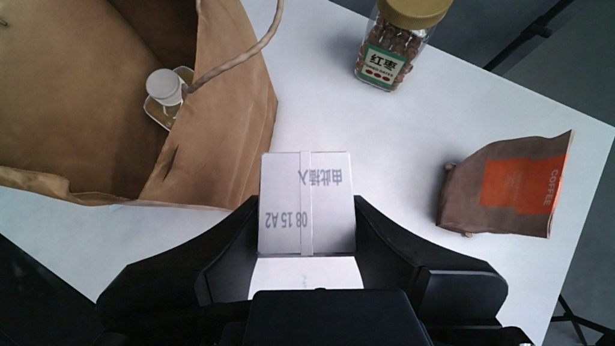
depth of the clear jar at (387, 68)
=> 36.9 centimetres.
Which of the brown package at (496, 205) and the spot at pixel (334, 233) is the camera farther from?
=> The brown package at (496, 205).
what is distance of the spot at pixel (519, 131) to the camera
=> 40.3 centimetres.
Work out how far the spot at pixel (508, 273) is from the camera's viewpoint.
=> 35.9 centimetres.
The brown package at (496, 205) from the clear jar at (387, 68), distance?
=> 25.1 centimetres.
camera to the spot at pixel (124, 165) distance pls
=> 30.3 centimetres.
